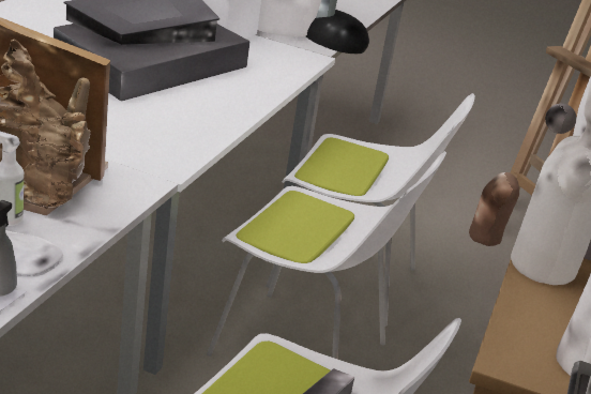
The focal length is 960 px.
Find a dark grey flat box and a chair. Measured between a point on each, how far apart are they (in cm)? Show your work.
Dark grey flat box: pixel (151, 6), depth ≈ 328.6 cm
Chair: pixel (360, 231), depth ≈ 306.9 cm
Offset in the image plane ≈ 103.3 cm
Depth offset = 328.6 − 306.9 = 21.7 cm
Distance = √(offset in the image plane² + depth offset²) = √(103.3² + 21.7²) = 105.6 cm
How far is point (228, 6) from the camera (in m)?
3.447
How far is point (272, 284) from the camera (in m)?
3.421
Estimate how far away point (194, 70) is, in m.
3.199
